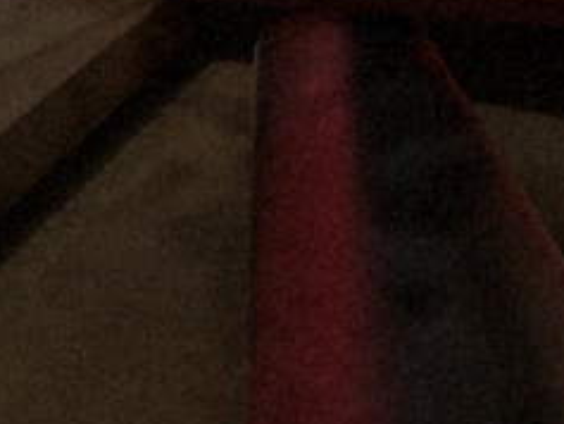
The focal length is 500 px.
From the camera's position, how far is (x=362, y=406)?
0.038 m

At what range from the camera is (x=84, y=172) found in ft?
0.398

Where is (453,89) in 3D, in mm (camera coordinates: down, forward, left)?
(-17, 70, -25)

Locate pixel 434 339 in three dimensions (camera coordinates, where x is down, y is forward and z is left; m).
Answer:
(0.011, 0.040, -0.013)

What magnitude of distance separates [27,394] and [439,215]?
0.063 meters

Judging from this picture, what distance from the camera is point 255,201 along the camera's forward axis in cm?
6.6

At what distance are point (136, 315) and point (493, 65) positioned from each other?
3.17 inches

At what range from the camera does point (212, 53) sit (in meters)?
0.152

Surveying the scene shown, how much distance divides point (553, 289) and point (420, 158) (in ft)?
0.076

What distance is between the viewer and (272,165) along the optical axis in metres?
0.069

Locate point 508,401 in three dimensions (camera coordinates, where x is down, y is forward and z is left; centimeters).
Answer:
(1.4, 3.4, -1.7)

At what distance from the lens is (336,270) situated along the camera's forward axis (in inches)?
1.95

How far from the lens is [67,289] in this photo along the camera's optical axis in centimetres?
9.0

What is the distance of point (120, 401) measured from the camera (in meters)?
0.067

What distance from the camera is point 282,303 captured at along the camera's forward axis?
1.95 inches
